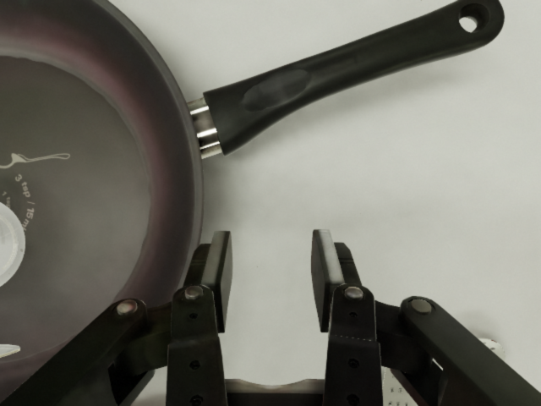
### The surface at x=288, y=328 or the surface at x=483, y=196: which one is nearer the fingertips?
The surface at x=288, y=328.

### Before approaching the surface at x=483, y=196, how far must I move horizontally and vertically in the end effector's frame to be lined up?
Right 170 millimeters / down 41 millimeters.

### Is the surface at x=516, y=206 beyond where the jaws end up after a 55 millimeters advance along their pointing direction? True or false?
True.

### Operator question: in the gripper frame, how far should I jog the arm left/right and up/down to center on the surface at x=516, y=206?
Right 196 millimeters / down 49 millimeters.

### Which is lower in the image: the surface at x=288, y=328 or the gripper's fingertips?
The surface at x=288, y=328.

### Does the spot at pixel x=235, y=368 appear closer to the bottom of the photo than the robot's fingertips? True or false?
True.

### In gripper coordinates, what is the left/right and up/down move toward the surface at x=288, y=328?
Right 13 millimeters / down 121 millimeters.

